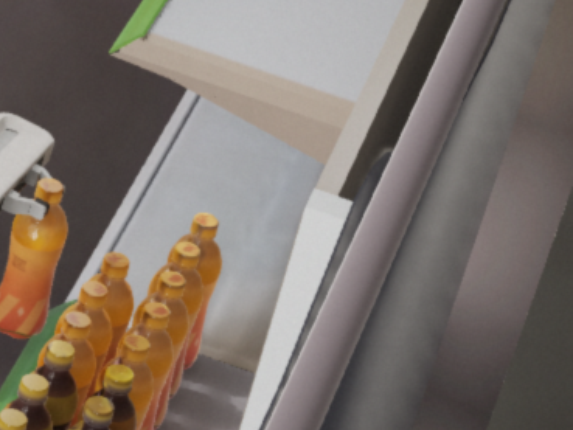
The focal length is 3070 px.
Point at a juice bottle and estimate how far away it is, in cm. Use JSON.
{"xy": [36, 249], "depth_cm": 355.5}
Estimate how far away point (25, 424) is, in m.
3.20
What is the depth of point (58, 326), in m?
3.45
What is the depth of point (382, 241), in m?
2.14
